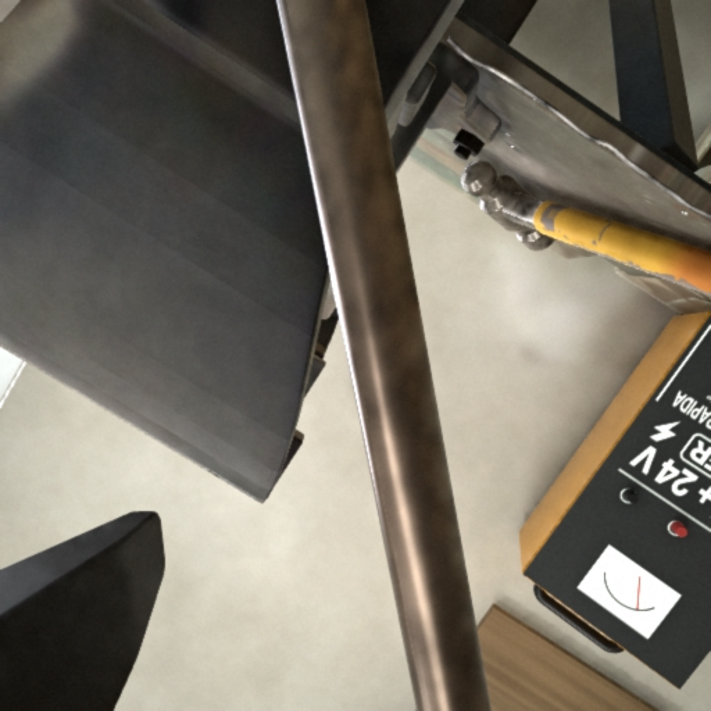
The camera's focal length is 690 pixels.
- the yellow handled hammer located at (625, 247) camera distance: 16.3 inches
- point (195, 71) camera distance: 5.6 inches
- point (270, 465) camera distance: 7.0 inches
